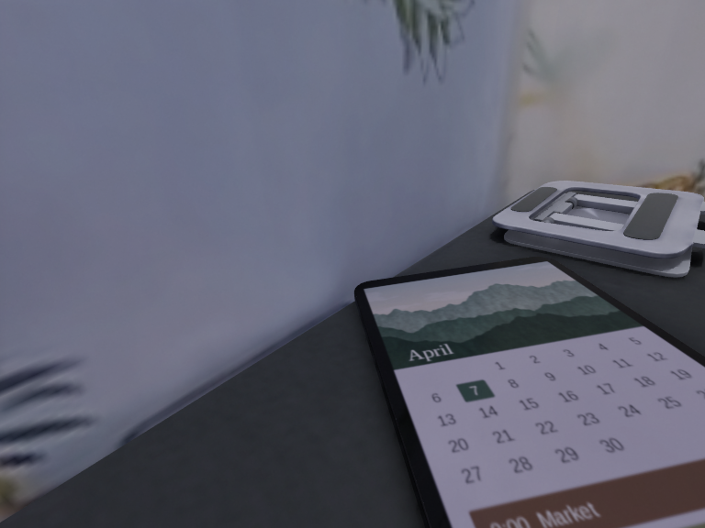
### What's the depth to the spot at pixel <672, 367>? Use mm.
145

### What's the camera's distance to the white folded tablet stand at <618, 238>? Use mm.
230

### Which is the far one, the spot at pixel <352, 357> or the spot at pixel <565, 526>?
spot at pixel <352, 357>

